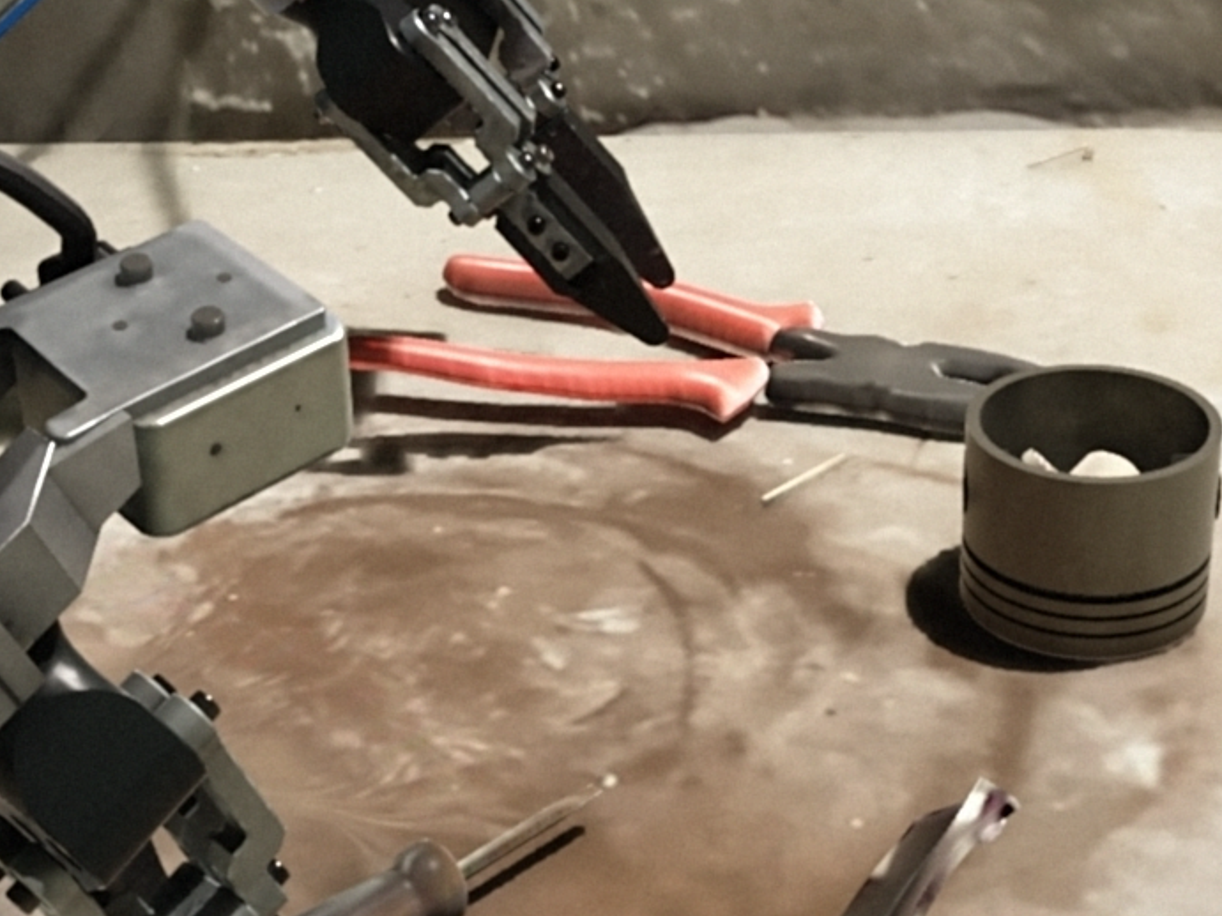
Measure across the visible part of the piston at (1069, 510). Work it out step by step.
Real size ≈ 6.1 cm
Endpoints: (962, 507), (1218, 515)
Apparent size = √((1218 − 962)² + (515 − 507)²) = 256 px
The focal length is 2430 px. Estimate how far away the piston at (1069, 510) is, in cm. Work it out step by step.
Distance from the camera = focal length × real size ÷ apparent size = 2430 × 6.1 ÷ 256 = 57.9 cm
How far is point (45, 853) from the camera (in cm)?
36.4
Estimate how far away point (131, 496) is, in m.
0.378
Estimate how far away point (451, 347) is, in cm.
71.4
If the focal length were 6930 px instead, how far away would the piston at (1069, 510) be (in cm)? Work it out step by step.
Distance from the camera = focal length × real size ÷ apparent size = 6930 × 6.1 ÷ 256 = 165.1 cm
